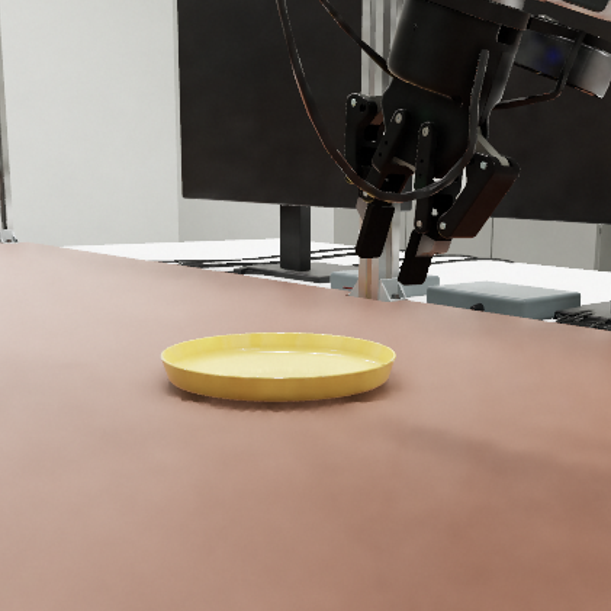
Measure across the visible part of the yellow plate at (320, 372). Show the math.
Real span ≈ 16.8 cm
Edge pixels: (163, 367), (391, 367)
Span in pixels = 391 − 163 = 228 px
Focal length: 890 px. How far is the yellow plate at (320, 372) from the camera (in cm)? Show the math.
Distance = focal length × real span ÷ span in pixels = 890 × 16.8 ÷ 228 = 65.6 cm
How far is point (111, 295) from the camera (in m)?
1.165
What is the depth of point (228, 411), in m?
0.608
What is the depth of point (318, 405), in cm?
63.0
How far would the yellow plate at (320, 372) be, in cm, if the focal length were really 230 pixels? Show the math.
Distance = focal length × real span ÷ span in pixels = 230 × 16.8 ÷ 228 = 16.9 cm
